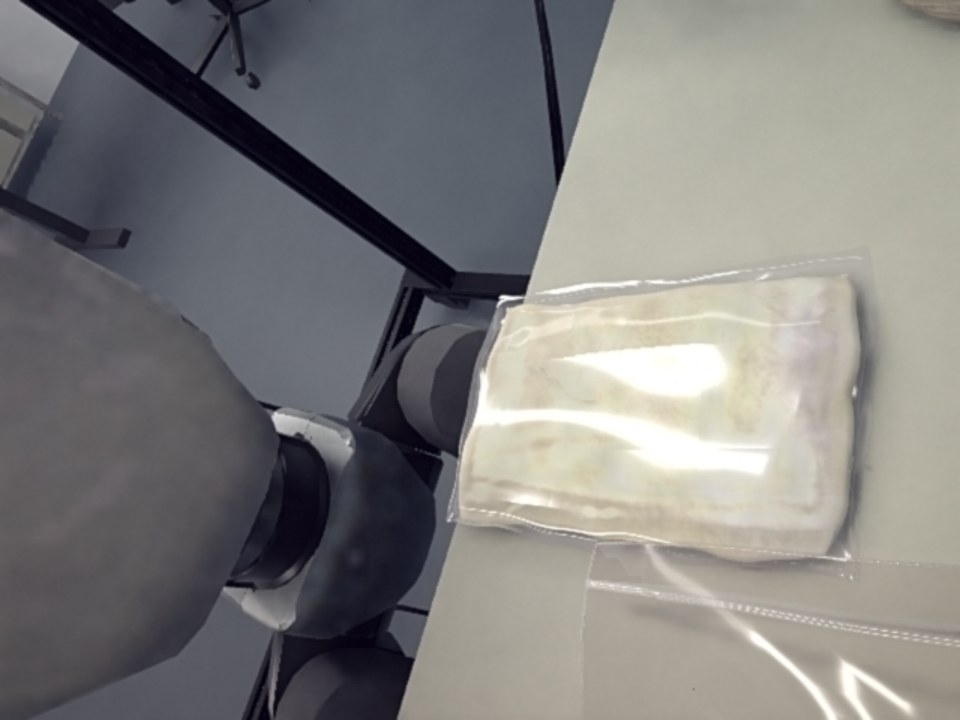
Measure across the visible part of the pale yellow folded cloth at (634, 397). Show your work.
Actual size ~ 14.6 cm
Endpoints: (469, 395), (871, 402)
Size in pixels = sqrt((871 - 469)**2 + (402 - 395)**2) = 402 px
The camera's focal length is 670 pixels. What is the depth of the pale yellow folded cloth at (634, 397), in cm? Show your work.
Depth = focal length * actual size / size in pixels = 670 * 14.6 / 402 = 24.3 cm
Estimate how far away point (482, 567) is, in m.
0.266
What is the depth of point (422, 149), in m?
1.679
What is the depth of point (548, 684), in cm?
23.4
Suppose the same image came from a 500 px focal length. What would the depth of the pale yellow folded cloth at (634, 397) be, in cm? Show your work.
Depth = focal length * actual size / size in pixels = 500 * 14.6 / 402 = 18.2 cm
